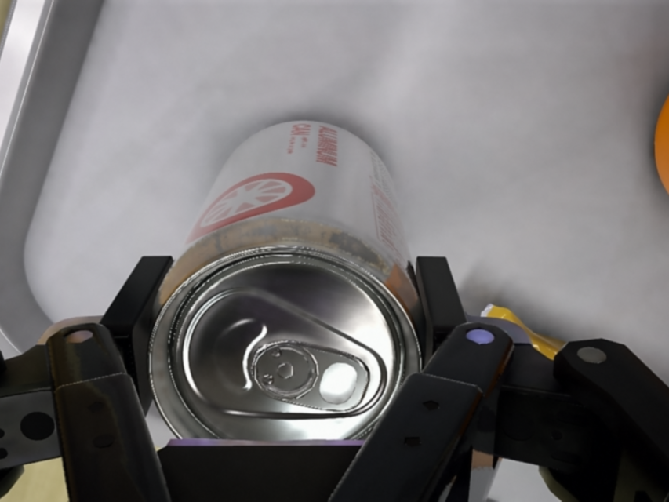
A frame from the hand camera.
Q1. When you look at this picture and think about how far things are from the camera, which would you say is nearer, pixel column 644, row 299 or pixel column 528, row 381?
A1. pixel column 528, row 381

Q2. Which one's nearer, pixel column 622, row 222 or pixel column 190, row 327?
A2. pixel column 190, row 327

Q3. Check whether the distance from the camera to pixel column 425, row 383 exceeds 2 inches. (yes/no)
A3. yes

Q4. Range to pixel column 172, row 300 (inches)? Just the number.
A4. 5.5

